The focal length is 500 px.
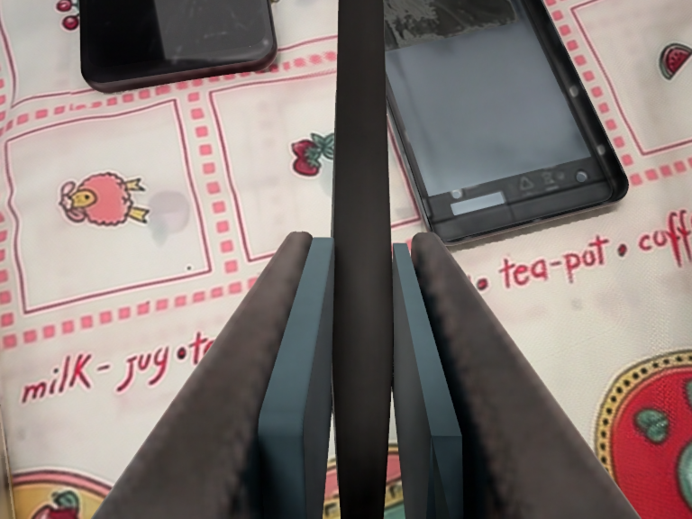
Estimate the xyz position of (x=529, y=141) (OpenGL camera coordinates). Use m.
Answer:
(0.070, 0.045, -0.193)

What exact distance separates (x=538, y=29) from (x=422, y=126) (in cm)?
6.8

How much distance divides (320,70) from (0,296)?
146 millimetres

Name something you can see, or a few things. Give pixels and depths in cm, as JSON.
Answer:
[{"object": "black tweezers", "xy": [362, 83], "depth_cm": 8.9}]

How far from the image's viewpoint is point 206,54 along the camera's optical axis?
0.648 ft

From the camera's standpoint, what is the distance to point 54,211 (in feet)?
0.598

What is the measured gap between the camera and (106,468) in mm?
160

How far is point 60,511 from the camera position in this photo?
0.156m

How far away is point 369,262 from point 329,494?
11.2cm

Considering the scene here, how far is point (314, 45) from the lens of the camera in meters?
0.209

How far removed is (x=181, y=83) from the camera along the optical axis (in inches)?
7.82

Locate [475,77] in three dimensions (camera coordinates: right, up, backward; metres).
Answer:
(0.052, 0.073, -0.202)

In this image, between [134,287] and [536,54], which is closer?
[134,287]

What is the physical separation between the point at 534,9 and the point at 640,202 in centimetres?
9.1

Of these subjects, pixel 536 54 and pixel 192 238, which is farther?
pixel 536 54

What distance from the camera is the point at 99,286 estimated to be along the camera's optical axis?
0.178 metres

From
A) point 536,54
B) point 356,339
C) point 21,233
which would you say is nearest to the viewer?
point 356,339

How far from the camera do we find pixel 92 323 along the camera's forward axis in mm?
174
